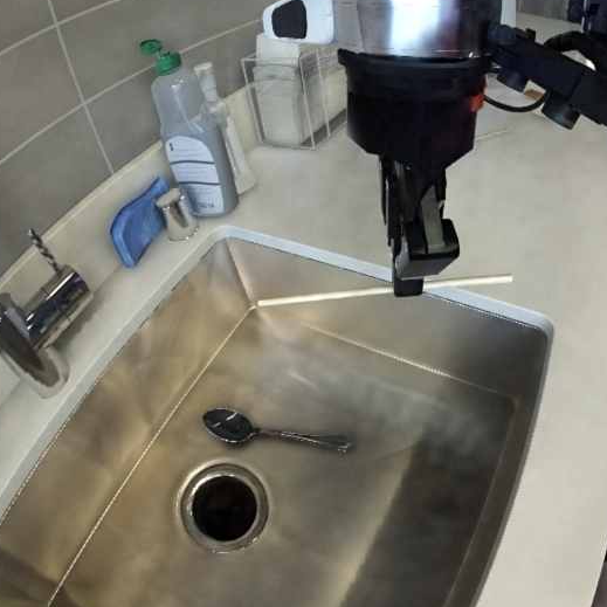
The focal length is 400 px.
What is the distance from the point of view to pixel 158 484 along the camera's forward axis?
0.470 m

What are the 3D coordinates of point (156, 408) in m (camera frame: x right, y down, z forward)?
(-0.199, 0.139, 0.504)

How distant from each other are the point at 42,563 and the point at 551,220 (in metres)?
0.764

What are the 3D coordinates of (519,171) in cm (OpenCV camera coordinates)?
(30.6, -19.2, 49.7)

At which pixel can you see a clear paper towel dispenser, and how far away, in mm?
[295, 107], 563 mm

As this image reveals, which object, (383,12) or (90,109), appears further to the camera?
(90,109)

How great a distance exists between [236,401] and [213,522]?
0.167m

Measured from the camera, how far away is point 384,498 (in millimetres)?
415

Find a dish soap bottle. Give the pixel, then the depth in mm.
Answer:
[202,137], 438 mm

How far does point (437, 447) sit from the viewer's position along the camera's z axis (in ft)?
1.451

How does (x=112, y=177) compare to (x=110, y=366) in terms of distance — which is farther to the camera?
(x=112, y=177)

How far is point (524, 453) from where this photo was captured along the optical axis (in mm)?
269

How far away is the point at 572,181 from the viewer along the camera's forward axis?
468mm

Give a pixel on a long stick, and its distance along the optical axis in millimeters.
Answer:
(317, 296), 305 millimeters

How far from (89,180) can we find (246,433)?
14.57 inches

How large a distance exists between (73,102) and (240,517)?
1.771 feet

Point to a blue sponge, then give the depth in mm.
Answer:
[130, 228], 457 mm

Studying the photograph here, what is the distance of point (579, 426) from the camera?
0.260 meters

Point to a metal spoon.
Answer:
(223, 425)

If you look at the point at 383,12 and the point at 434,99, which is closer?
the point at 383,12

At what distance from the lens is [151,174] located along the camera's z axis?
0.492 metres

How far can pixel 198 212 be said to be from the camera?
0.525 metres
